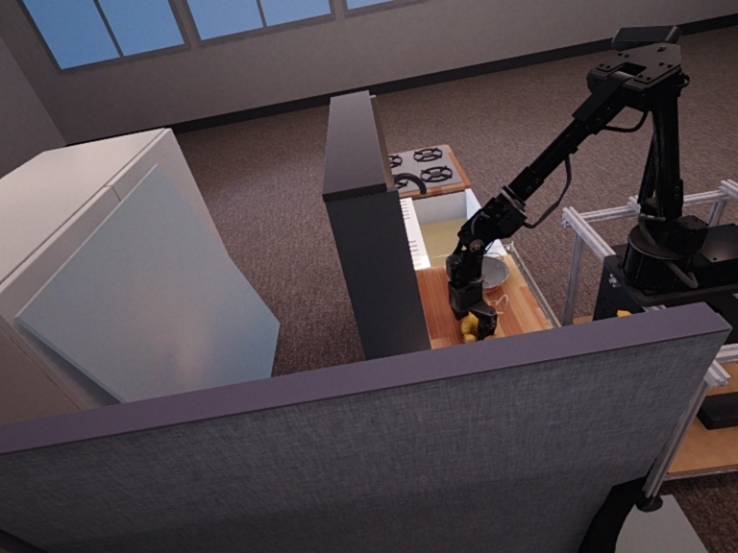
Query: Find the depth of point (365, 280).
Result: ~0.44 meters
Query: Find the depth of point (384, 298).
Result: ~0.46 meters
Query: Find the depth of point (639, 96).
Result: ~0.46 meters
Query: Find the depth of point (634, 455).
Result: ~0.47 meters
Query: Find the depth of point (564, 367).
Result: ~0.35 meters
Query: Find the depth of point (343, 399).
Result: ~0.35 meters
